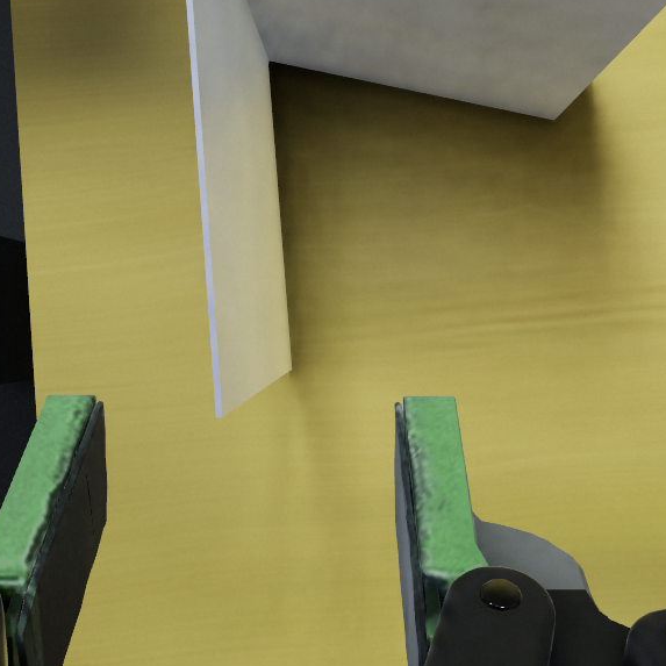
Which one is more in the foreground, point (419, 653) or point (649, 215)?
Point (419, 653).
Give me the depth of point (200, 181). Answer in inches.
About 10.5 inches.
Depth to point (529, 599), please. Answer in inches.
About 4.6 inches.
